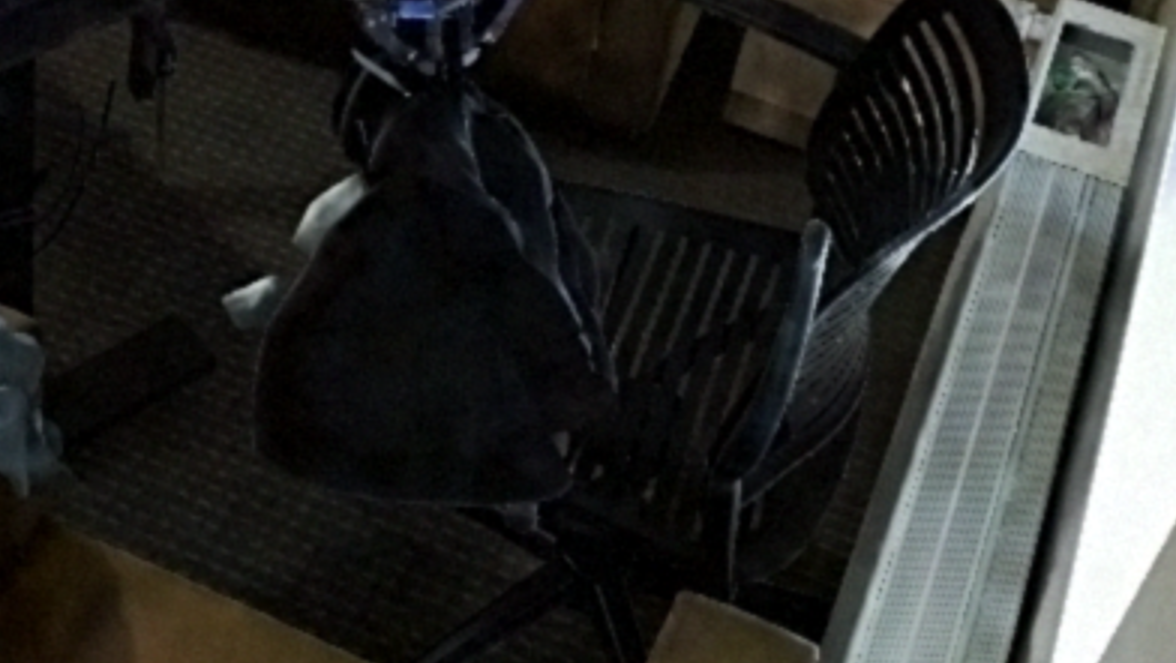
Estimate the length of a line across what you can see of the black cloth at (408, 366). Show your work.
Physical span ≈ 30.4 cm
Opposite edges: (343, 494), (527, 138)
Span in pixels = √((527 − 343)² + (494 − 138)²) = 401 px
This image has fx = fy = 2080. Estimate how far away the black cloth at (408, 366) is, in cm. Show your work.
Depth = focal length × physical span / span in pixels = 2080 × 30.4 / 401 = 157.7 cm
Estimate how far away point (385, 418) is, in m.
1.49
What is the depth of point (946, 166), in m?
1.80
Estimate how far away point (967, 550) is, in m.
1.73
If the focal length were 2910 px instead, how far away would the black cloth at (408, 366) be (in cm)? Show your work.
Depth = focal length × physical span / span in pixels = 2910 × 30.4 / 401 = 220.6 cm
